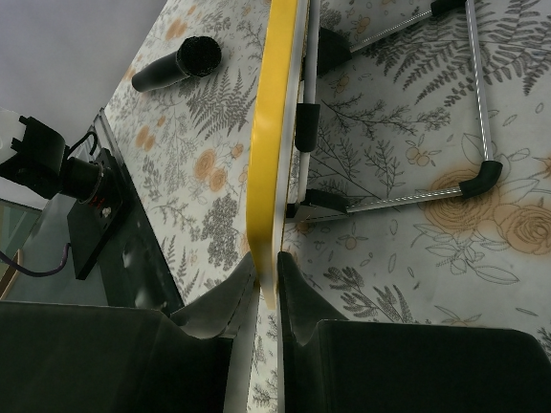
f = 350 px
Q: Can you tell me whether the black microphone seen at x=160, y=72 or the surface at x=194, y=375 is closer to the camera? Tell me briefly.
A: The nearer one is the surface at x=194, y=375.
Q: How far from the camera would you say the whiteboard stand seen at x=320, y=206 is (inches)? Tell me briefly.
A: It's 9.7 inches away.
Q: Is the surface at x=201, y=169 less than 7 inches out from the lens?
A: no
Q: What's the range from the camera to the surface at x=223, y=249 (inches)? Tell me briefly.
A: It's about 13.8 inches away.
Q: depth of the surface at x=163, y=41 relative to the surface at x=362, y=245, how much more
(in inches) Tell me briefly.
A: It's 15.9 inches deeper.
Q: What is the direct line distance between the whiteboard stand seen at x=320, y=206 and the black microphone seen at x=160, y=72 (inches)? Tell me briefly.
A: Straight line: 15.4 inches.
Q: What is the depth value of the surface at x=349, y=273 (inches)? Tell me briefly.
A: It's roughly 9.9 inches from the lens.
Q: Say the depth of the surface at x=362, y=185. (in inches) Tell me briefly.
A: Somewhere near 10.5 inches.
